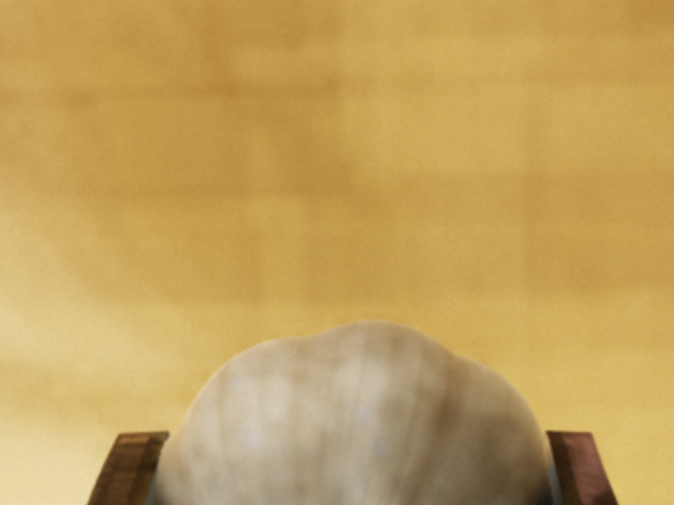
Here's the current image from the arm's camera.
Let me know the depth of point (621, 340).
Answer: Around 9.7 in.
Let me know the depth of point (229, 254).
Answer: Around 9.5 in.
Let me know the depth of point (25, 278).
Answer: Around 9.7 in.
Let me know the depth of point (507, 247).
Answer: Around 9.3 in.
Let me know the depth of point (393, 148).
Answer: Around 8.9 in.
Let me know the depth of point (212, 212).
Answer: Around 9.3 in.
